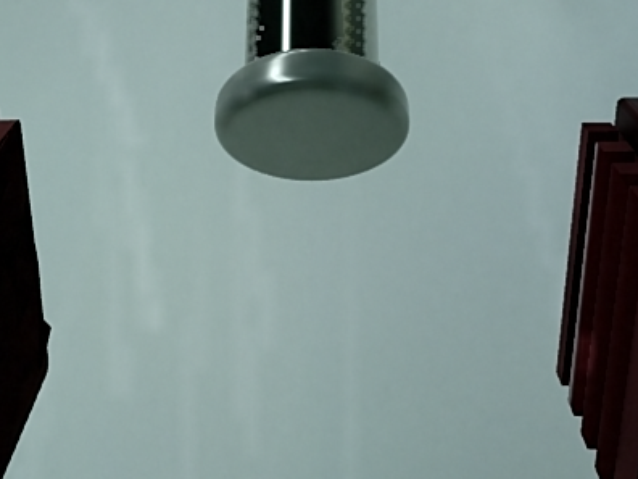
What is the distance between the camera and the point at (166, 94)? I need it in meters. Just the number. 0.481
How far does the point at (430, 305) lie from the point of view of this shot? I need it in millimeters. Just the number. 364
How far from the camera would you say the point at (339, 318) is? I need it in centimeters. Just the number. 38.5
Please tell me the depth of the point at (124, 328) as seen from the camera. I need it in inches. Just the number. 17.7
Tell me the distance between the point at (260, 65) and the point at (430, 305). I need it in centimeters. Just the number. 28.4
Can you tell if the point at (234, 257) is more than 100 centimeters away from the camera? No
